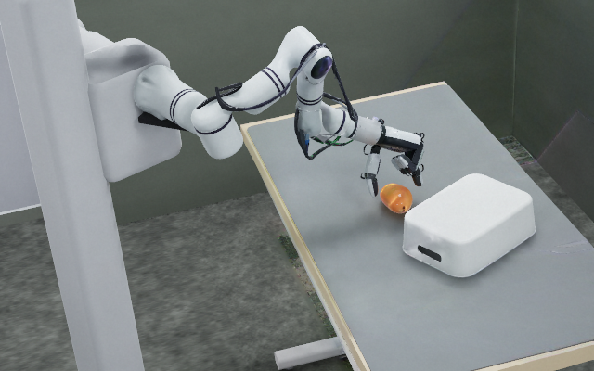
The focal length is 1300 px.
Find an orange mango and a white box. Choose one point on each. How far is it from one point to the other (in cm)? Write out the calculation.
Orange mango: pixel (399, 194), depth: about 304.4 cm
White box: pixel (495, 215), depth: about 287.3 cm
Offset across the image: about 20.3 cm
Depth offset = 304.4 - 287.3 = 17.1 cm
Distance = sqrt(offset across the image^2 + depth offset^2) = sqrt(20.3^2 + 17.1^2) = 26.5 cm
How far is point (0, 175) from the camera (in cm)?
455.8
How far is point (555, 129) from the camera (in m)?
4.472
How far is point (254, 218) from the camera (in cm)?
454.5
